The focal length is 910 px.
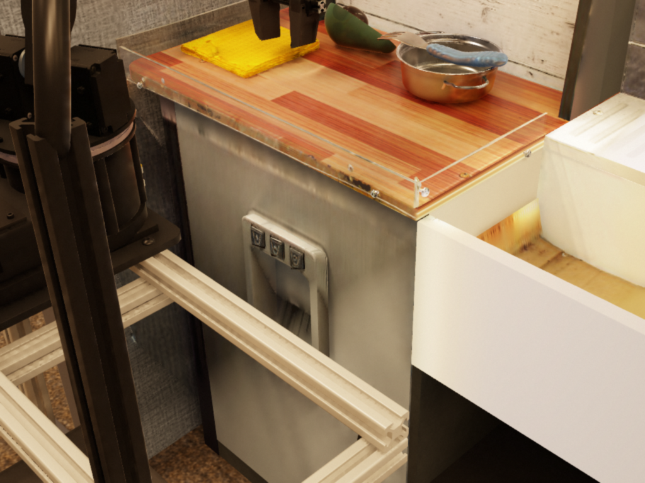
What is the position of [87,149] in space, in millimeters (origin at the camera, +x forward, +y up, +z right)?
(320, 32, -82)

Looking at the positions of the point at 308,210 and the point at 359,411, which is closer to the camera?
the point at 359,411

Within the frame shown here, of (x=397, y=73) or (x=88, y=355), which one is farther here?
(x=397, y=73)

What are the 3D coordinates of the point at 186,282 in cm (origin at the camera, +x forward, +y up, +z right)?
(60.2, -2.7, -9.0)

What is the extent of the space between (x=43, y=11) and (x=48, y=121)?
1.38 inches

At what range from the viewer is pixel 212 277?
98.7 cm

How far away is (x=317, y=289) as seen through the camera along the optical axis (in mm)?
824

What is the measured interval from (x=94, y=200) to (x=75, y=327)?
5.3cm

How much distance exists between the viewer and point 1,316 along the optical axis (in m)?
0.567

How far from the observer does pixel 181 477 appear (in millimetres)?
1145

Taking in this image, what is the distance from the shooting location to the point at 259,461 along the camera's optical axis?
1092mm

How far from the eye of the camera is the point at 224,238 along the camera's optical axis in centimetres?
93.3

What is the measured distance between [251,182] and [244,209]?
3.8 centimetres

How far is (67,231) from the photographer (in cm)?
32.8

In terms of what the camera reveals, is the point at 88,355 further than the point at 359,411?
No

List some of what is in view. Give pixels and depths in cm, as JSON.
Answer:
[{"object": "avocado", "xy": [351, 26], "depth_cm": 90.1}, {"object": "blue handled fork", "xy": [488, 61], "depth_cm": 79.5}]

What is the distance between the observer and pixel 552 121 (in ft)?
2.575

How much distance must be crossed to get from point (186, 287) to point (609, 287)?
36.3 centimetres
